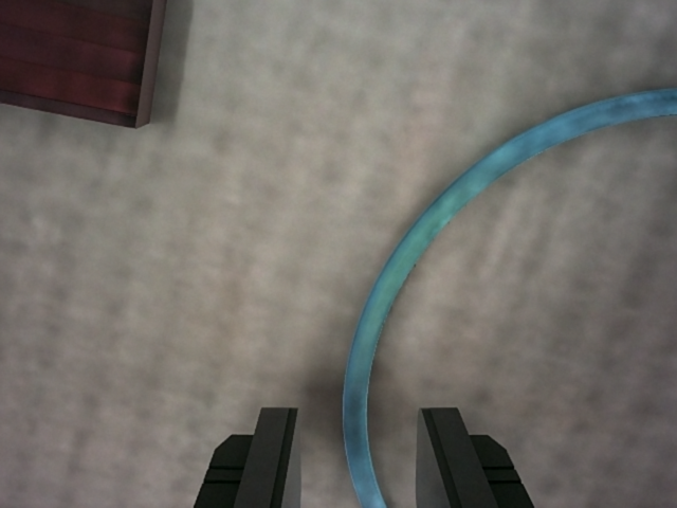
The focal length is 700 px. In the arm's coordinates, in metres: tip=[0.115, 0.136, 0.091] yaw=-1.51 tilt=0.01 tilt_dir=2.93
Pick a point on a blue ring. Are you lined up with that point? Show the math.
Blue ring: at (357, 461)
Spot straight below the gripper: (357, 419)
Gap right in the picture ≈ 0.000 m
Gap up in the picture ≈ -0.010 m
Picture right, in the arm's axes = (cos(yaw), sin(yaw)) = (cos(-1.51), sin(-1.51)) = (0.061, -0.998)
Picture up, in the arm's axes = (-sin(yaw), cos(yaw)) = (0.998, 0.061)
Move = gap right * picture right + gap up * picture up = 0.000 * (0.061, -0.998) + (-0.010) * (0.998, 0.061) = (-0.010, -0.001) m
Target = tip + move = (0.115, 0.136) + (-0.010, -0.001) = (0.105, 0.135) m
Distance to move = sqrt((-0.010)^2 + (-0.001)^2) = 0.010 m
Lined up (within 0.02 m)? 0.010 < 0.02, so yes
